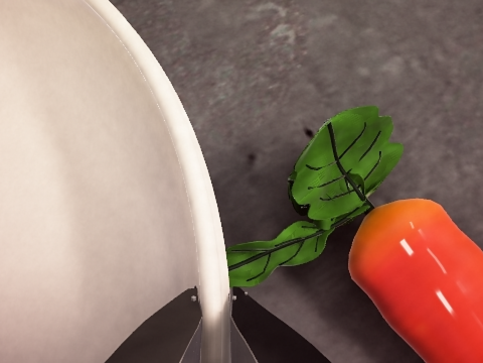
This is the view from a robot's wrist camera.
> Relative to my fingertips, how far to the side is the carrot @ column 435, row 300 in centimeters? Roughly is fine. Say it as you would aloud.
Right by seven centimetres.
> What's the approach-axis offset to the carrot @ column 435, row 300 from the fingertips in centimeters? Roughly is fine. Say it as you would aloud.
Eight centimetres.
